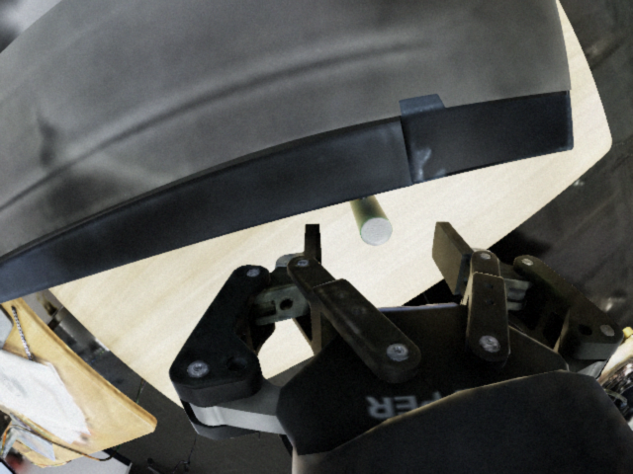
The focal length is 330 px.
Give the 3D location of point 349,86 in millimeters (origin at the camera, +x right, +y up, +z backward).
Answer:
(11, 51, -101)

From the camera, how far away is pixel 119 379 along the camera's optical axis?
148.1 cm

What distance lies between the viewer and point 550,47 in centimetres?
9.2

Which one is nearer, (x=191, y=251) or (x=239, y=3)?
(x=239, y=3)

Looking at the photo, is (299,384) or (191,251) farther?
(191,251)

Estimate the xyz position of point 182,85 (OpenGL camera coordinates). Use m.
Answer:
(-0.047, 0.053, -0.099)

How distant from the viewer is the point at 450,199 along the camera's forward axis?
15.33 inches

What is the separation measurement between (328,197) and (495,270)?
0.069m

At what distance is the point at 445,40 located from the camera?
3.69 inches

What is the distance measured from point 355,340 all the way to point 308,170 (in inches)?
2.45

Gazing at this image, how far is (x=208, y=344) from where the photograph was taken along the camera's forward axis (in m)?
0.083

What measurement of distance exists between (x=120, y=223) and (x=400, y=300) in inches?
15.74

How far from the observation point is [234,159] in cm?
11.1

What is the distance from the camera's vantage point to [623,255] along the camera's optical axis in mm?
1196

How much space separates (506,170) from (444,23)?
34.8 cm

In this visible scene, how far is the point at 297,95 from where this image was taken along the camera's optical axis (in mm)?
102

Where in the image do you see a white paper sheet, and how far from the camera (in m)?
(51, 426), 0.525 m
